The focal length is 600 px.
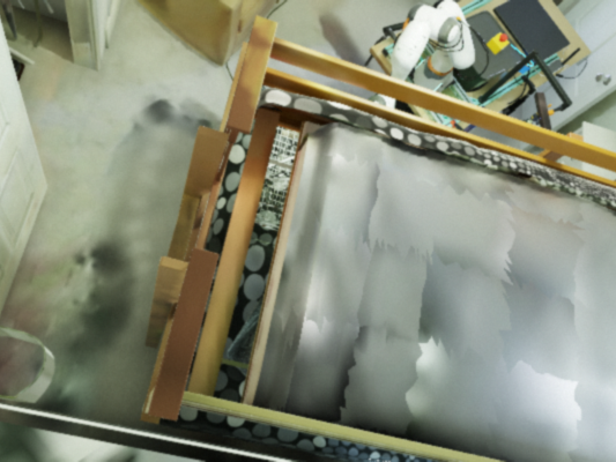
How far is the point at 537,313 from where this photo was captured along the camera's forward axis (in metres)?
1.794

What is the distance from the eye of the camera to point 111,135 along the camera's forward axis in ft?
10.990

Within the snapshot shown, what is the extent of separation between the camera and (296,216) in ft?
5.692

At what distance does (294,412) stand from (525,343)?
0.706 m

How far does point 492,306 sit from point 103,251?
2140mm

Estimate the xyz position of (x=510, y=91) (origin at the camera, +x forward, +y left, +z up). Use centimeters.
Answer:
(319.3, -107.1, 73.7)

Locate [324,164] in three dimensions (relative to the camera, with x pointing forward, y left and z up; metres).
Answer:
(1.784, -0.048, 0.198)

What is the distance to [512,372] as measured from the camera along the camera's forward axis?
67.34 inches

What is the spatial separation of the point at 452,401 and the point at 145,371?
6.115ft

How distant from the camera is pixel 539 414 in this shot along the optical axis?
5.578ft

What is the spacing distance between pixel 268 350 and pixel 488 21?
7.318ft

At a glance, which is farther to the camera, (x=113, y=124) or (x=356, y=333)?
(x=113, y=124)

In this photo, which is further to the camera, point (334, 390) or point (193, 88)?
point (193, 88)

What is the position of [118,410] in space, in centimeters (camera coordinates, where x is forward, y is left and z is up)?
(294.0, 93.3, -88.5)

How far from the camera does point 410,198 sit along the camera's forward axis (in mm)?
1784

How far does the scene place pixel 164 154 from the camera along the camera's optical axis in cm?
340.2

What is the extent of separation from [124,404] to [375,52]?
2156 mm

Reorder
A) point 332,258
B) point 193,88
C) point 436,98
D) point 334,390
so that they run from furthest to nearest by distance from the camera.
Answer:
point 193,88 > point 436,98 > point 332,258 > point 334,390

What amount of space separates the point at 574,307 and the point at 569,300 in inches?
1.07

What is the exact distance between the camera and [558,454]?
1684 mm

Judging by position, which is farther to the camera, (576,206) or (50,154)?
(50,154)

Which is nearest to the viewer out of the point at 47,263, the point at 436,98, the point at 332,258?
the point at 332,258

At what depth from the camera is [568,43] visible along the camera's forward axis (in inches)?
122.35
